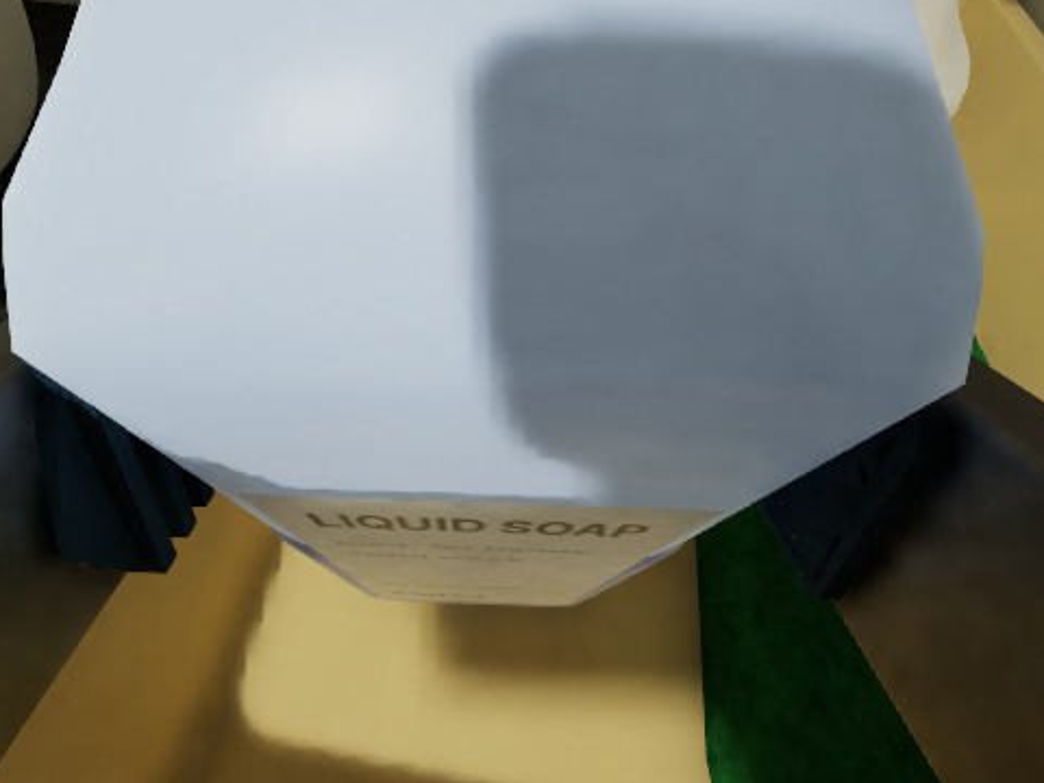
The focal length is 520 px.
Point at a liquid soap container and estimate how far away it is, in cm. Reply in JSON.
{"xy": [592, 116], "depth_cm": 2.4}
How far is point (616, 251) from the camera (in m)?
0.026
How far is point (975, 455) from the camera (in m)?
0.035
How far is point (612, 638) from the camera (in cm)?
15.6
